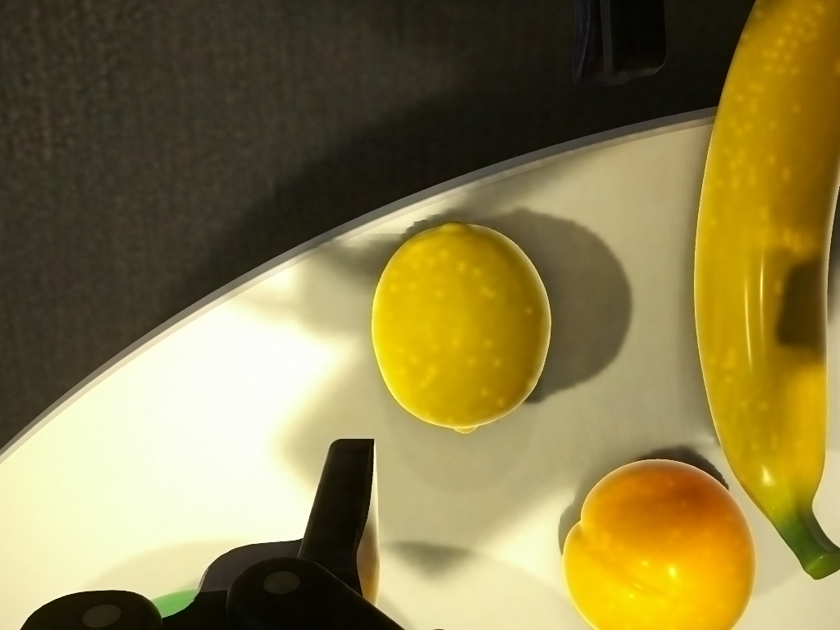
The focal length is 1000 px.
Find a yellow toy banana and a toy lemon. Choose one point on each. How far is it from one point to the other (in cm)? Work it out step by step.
Yellow toy banana: at (769, 155), depth ≈ 27.5 cm
Toy lemon: at (443, 318), depth ≈ 27.3 cm
Offset in the image plane ≈ 10.0 cm
Depth offset = 27.5 - 27.3 = 0.2 cm
Distance = sqrt(offset in the image plane^2 + depth offset^2) = sqrt(10.0^2 + 0.2^2) = 10.0 cm
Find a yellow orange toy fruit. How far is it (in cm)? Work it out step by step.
Position in the image: (650, 547)
Opposite edges: (564, 544), (754, 544)
Size in the image = 754 - 564 = 190 px
True size ≈ 5.8 cm
Distance from the camera = focal length * true size / size in the image = 1000 * 5.8 / 190 = 30.5 cm
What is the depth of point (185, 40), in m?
1.02
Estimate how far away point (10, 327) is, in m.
1.12
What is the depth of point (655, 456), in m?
0.34
